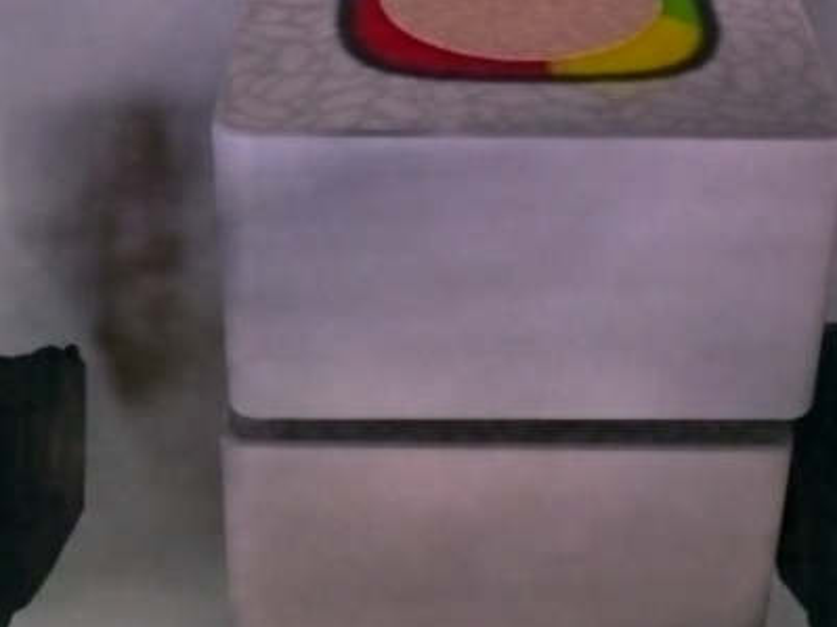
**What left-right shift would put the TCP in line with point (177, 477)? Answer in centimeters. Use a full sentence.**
Taken left-right from the claw, point (177, 477) is located 2.1 centimeters to the left.

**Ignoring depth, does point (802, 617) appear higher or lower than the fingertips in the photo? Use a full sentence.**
Point (802, 617) is lower in the photo.

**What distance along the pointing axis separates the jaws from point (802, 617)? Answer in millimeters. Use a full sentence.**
Counting only the direction the gripper points, point (802, 617) is ahead of the jaw tips by 15 millimeters.

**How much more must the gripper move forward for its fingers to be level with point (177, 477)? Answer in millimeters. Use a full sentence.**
In the pointing direction, the distance still to close between the jaws and point (177, 477) is 10 millimeters.

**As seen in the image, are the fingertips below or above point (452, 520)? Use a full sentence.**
The fingertips appear above point (452, 520) in the image.

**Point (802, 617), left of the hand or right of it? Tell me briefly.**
Relative to my fingers, point (802, 617) is on my right.

